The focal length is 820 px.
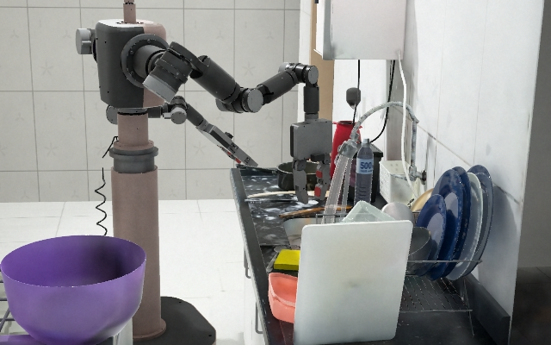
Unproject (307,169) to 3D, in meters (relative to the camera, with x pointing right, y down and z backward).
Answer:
(0.118, -0.011, -3.002)

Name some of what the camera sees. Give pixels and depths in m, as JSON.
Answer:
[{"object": "purple plastic bowl", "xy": [100, 288], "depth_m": 1.588}, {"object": "water bottle", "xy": [365, 153], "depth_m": 2.630}, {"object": "white cutting board", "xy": [327, 307], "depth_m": 1.733}, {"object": "translucent column", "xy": [344, 158], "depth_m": 2.353}]

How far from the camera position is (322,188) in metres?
2.727

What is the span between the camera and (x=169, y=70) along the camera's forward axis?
2283 millimetres

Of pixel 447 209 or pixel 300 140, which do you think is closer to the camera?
pixel 447 209

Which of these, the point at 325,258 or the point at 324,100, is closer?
the point at 325,258

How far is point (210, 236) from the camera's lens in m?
4.614

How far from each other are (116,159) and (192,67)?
0.503 m

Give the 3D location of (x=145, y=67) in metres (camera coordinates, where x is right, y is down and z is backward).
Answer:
(-0.376, -0.304, -2.383)

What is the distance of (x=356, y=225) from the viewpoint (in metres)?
1.644

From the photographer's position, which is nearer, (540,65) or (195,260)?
(540,65)

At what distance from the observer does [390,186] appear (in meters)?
2.471

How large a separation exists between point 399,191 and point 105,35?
103.3 cm

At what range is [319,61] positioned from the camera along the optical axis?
4.544m

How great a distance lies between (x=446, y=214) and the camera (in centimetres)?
180.2

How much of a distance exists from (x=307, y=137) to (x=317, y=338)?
98.4cm

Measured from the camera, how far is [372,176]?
8.986ft

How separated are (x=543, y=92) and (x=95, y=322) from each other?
9.837ft
